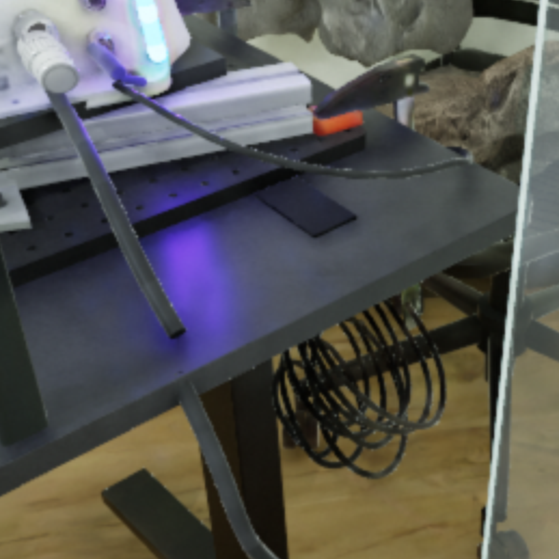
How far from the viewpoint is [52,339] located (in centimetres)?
61.8

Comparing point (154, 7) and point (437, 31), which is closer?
point (154, 7)

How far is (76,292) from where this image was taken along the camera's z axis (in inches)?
25.81

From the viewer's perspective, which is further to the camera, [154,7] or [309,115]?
[309,115]

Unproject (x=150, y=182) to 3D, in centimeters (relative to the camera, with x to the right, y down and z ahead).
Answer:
(-8.7, -6.6, 74.2)

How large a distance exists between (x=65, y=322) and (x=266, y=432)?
447mm

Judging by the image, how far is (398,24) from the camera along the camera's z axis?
1362 millimetres

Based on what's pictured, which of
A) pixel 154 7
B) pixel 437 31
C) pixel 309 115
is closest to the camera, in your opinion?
pixel 154 7

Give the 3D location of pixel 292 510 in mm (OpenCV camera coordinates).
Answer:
(18, 333, 1482)

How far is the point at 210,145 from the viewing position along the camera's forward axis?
2.481 feet

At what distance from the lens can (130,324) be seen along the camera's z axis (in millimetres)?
626

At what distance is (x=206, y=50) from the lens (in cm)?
77.3

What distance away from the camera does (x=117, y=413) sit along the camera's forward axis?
0.566 meters

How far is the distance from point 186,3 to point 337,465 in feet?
1.451

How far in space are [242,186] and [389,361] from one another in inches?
9.49

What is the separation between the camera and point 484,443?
5.142 ft

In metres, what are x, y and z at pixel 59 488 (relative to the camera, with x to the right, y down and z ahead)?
(-0.317, 0.307, 1.550)

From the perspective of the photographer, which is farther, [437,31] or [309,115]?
[437,31]

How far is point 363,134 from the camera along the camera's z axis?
78.6cm

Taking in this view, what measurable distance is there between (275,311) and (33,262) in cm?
15.2

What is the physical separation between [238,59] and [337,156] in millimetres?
176

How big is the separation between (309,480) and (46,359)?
0.975 meters

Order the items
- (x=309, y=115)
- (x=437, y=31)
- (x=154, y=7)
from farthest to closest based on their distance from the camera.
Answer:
(x=437, y=31) > (x=309, y=115) > (x=154, y=7)
